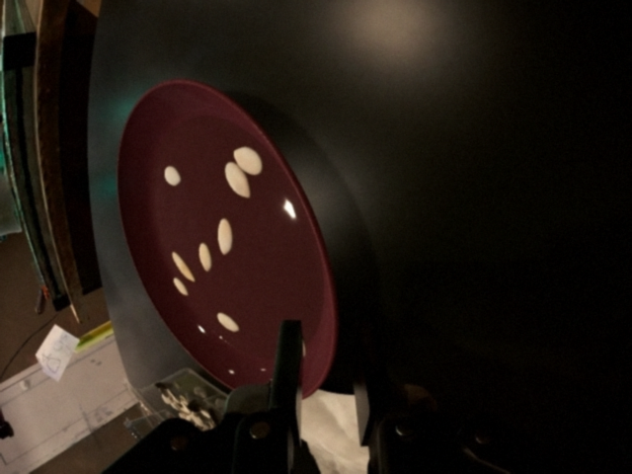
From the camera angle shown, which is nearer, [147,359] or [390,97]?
[390,97]

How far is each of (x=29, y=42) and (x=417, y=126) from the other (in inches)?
14.38

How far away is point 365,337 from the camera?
9.3 centimetres

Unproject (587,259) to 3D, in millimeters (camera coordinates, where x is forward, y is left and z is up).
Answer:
(70, -82, -7)

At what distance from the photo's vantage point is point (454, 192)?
0.090 m

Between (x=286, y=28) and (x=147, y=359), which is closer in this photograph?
(x=286, y=28)

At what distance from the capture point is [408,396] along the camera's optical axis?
74mm

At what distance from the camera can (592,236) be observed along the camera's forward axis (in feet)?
0.221

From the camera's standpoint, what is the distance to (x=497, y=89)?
0.072 meters

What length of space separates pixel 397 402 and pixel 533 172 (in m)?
0.074

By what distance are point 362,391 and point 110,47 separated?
0.951ft

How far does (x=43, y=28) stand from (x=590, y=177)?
395mm

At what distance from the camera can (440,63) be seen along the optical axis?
0.257 feet

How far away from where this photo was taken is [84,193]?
0.363 m

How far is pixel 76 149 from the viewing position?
1.014 feet

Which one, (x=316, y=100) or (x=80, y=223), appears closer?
(x=316, y=100)

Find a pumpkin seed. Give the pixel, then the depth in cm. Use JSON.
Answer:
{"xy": [242, 186], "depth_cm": 13.5}

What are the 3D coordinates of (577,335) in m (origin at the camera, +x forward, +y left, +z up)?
(0.077, -0.088, -0.033)
